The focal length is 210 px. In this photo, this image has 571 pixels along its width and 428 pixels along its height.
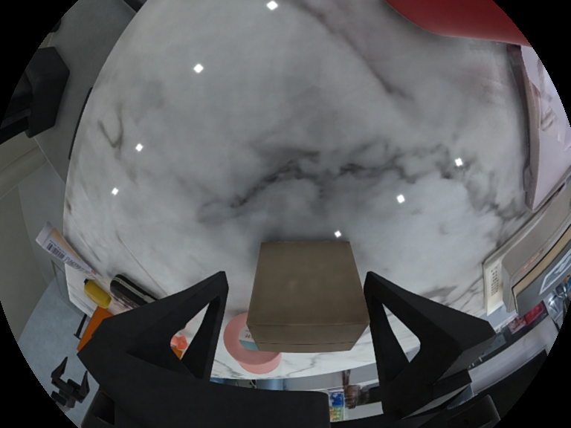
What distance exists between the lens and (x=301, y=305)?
87 mm

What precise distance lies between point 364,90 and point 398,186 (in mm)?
54

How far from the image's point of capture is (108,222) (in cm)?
12.7

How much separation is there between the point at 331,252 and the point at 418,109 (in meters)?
0.09

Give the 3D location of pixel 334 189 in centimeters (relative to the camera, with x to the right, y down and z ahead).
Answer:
(2.6, -1.2, 10.4)

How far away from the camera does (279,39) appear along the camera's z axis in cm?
6.3

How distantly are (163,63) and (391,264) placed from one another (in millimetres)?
188

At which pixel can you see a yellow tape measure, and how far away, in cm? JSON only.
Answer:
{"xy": [88, 288], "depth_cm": 18.7}

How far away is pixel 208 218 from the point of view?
0.388ft

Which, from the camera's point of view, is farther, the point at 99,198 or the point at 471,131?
the point at 99,198

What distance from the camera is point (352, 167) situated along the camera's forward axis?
0.10 m

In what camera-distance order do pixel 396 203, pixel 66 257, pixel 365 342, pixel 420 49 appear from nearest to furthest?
1. pixel 420 49
2. pixel 396 203
3. pixel 66 257
4. pixel 365 342

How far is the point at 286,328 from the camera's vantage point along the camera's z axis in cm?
8.1

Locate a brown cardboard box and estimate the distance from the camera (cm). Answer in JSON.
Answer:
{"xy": [311, 288], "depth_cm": 9.4}

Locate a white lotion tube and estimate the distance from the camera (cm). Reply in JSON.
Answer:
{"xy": [59, 246], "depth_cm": 13.4}

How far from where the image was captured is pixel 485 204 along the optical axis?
0.10m

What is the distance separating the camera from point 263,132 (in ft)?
0.29

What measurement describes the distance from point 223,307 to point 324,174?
3.57 inches

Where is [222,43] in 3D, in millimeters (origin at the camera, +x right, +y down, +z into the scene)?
(-27, -73, 64)

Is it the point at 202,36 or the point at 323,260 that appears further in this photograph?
the point at 323,260
